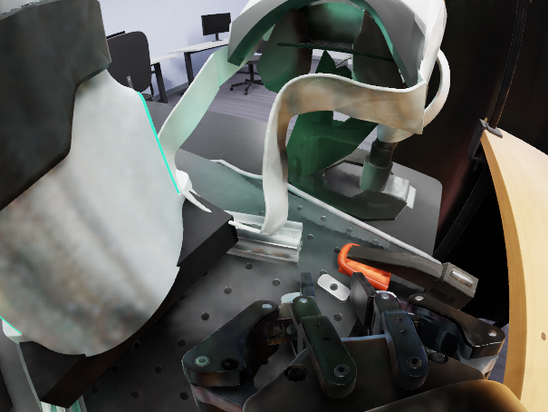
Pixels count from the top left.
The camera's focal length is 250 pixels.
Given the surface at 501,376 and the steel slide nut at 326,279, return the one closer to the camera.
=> The steel slide nut at 326,279.
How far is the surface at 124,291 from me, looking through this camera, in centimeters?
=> 9.5 cm.
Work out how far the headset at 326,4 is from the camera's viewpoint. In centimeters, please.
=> 14.1 cm.
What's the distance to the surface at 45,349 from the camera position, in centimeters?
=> 8.1 cm.
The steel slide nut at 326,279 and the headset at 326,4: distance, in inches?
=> 8.2 in.
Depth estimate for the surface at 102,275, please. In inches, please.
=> 3.3 in.
